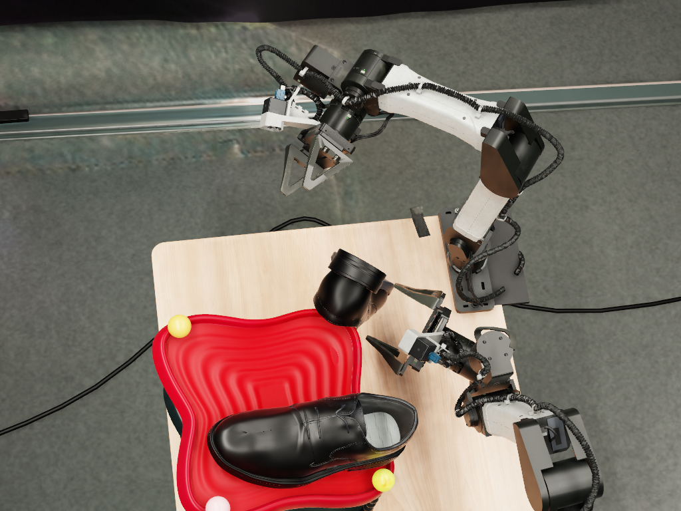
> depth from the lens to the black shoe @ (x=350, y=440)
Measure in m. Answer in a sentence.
The estimated depth of the black shoe @ (x=350, y=440) from the camera is 1.53 m.
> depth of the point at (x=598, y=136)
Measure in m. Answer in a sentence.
The estimated depth of the point at (x=598, y=136) from the camera is 3.06 m.
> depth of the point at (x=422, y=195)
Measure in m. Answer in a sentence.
The estimated depth of the point at (x=422, y=195) from the camera is 2.95 m.
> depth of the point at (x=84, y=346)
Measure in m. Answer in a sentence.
The estimated depth of the point at (x=84, y=346) from the camera is 2.71 m.
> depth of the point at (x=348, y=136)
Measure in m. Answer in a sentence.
The estimated depth of the point at (x=348, y=136) from the camera is 1.84 m.
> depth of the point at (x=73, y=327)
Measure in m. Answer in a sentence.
The estimated depth of the point at (x=73, y=327) from the camera is 2.72 m.
